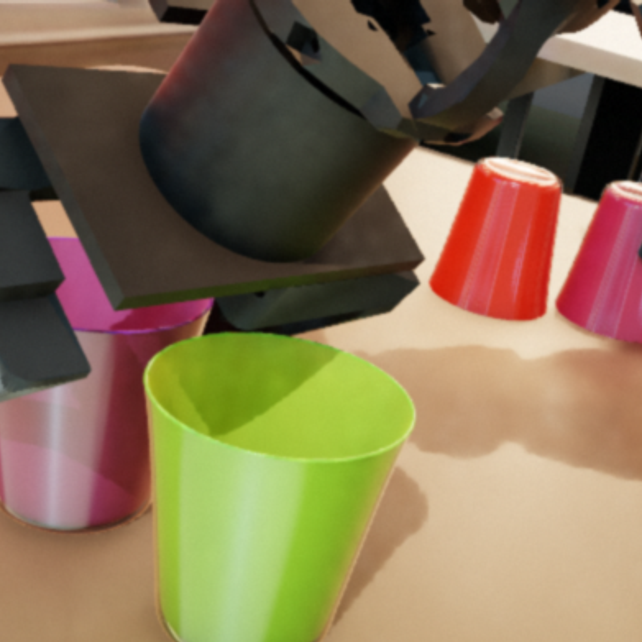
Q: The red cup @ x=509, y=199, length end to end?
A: Roughly 9.9 centimetres.
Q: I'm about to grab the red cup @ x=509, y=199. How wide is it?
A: Roughly 6.3 centimetres.
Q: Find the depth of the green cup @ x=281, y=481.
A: Roughly 26.7 centimetres.
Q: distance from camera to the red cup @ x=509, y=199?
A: Roughly 60.2 centimetres.
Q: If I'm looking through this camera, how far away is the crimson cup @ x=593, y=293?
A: Roughly 62.8 centimetres.
